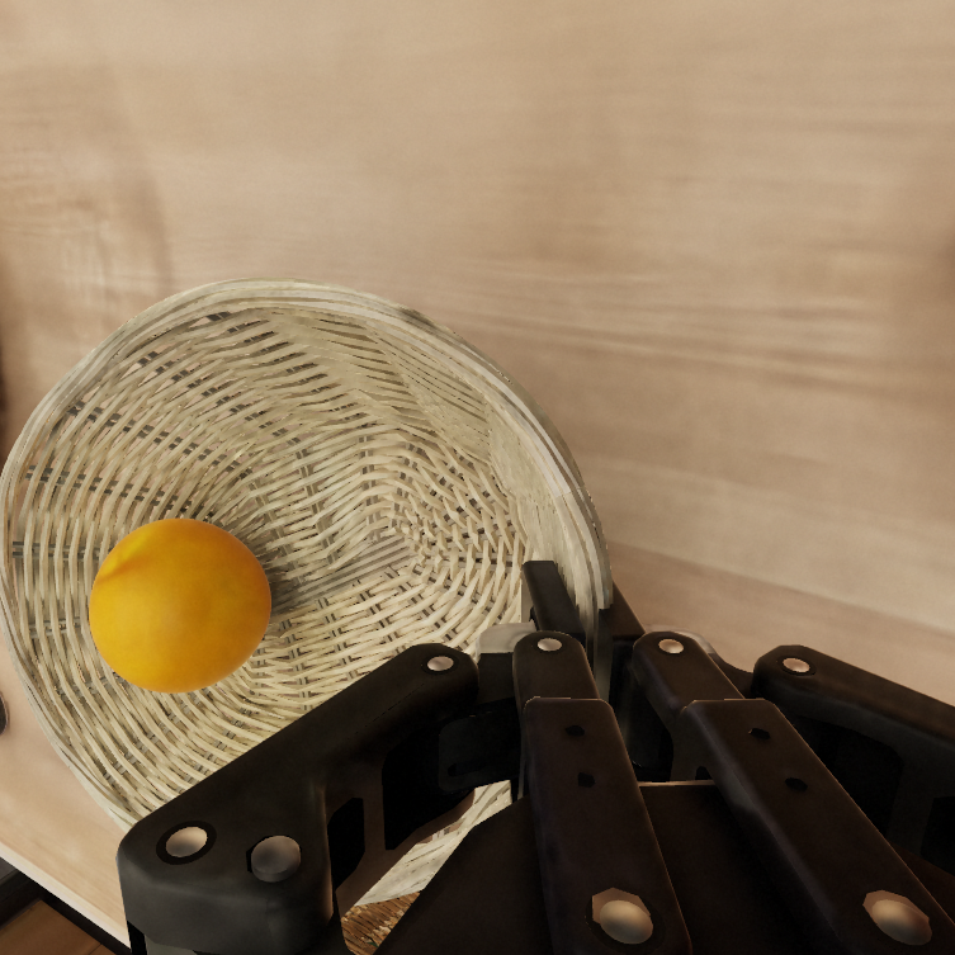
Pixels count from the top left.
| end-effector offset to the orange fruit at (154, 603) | Left 11.0 cm, down 2.1 cm, forward 4.2 cm. |
